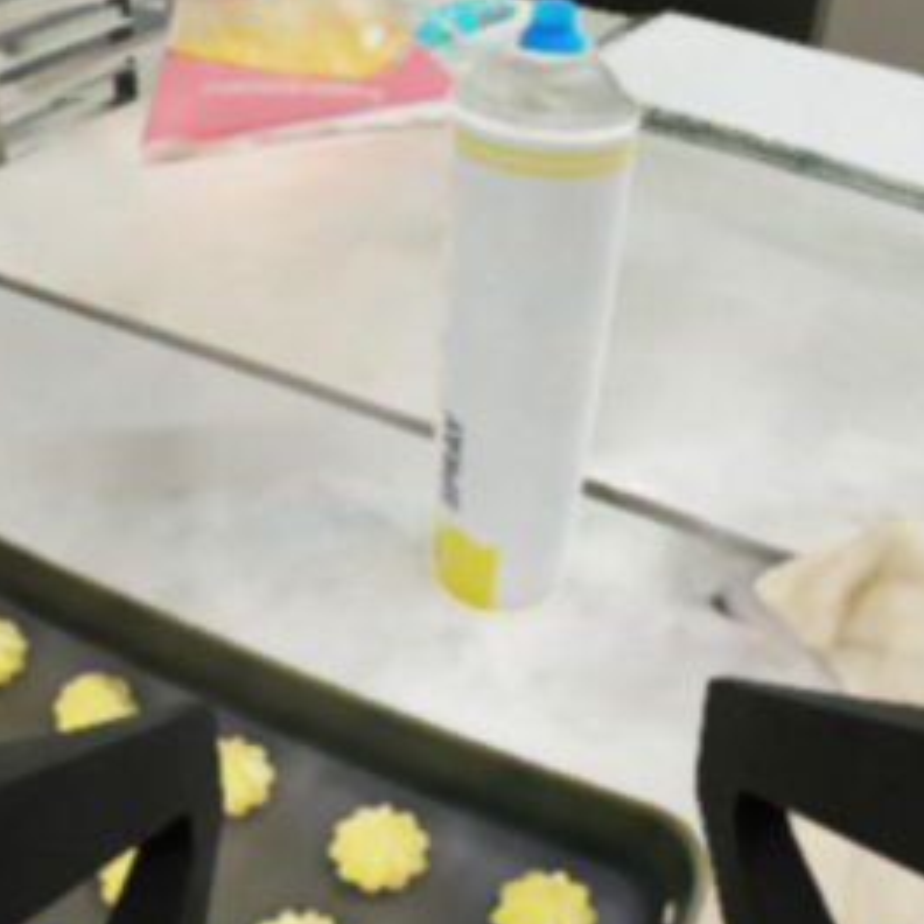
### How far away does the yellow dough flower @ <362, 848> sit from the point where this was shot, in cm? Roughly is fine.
33 cm.

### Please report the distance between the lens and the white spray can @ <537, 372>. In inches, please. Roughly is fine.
14 in.

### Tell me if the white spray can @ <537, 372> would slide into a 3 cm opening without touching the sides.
Nope.

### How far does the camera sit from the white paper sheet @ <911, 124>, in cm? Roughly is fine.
95 cm.

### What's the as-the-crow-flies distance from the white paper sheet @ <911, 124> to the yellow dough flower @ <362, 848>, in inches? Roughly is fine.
38 in.

